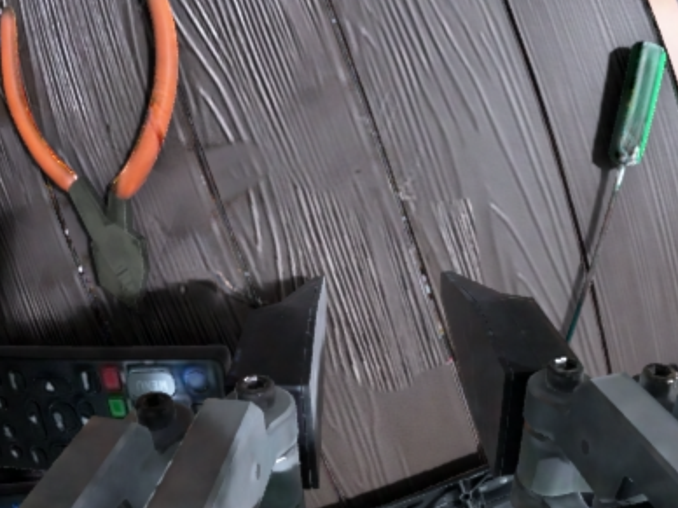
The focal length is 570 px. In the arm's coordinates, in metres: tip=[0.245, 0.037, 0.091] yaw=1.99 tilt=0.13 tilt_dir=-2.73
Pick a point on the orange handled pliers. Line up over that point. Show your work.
Orange handled pliers: pixel (114, 236)
Spot straight below the gripper: (373, 244)
Offset right in the image: about -0.086 m
Offset up in the image: about 0.008 m
Image right, in the arm's axes = (cos(yaw), sin(yaw)) = (cos(1.99), sin(1.99)) = (-0.407, 0.913)
Image up, in the arm's axes = (-sin(yaw), cos(yaw)) = (-0.913, -0.407)
Move = offset right * image right + offset up * image up = -0.086 * (-0.407, 0.913) + 0.008 * (-0.913, -0.407) = (0.028, -0.082) m
Target = tip + move = (0.245, 0.037) + (0.028, -0.082) = (0.273, -0.045) m
Length of the move = sqrt(0.028^2 + (-0.082)^2) = 0.087 m
Lined up before moving (within 0.02 m)? 0.087 >= 0.02, so no
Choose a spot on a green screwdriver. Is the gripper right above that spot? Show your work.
Green screwdriver: pixel (640, 81)
Spot straight below the gripper: (373, 244)
Offset right in the image: about 0.090 m
Offset up in the image: about 0.053 m
Image right, in the arm's axes = (cos(yaw), sin(yaw)) = (cos(1.99), sin(1.99)) = (-0.407, 0.913)
Image up, in the arm's axes = (-sin(yaw), cos(yaw)) = (-0.913, -0.407)
Move = offset right * image right + offset up * image up = 0.090 * (-0.407, 0.913) + 0.053 * (-0.913, -0.407) = (-0.085, 0.061) m
Target = tip + move = (0.245, 0.037) + (-0.085, 0.061) = (0.160, 0.098) m
Length of the move = sqrt((-0.085)^2 + 0.061^2) = 0.105 m
Lined up (within 0.02 m)? 0.105 >= 0.02, so no
